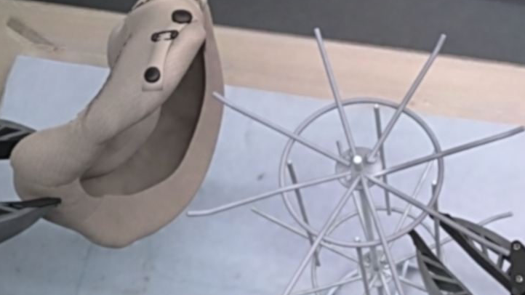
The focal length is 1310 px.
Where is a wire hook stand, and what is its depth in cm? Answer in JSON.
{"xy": [353, 161], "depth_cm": 80.4}
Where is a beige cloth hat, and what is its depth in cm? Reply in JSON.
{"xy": [169, 89], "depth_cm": 80.3}
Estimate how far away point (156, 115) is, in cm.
96.7
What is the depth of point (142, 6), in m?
0.842
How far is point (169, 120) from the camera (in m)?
1.041
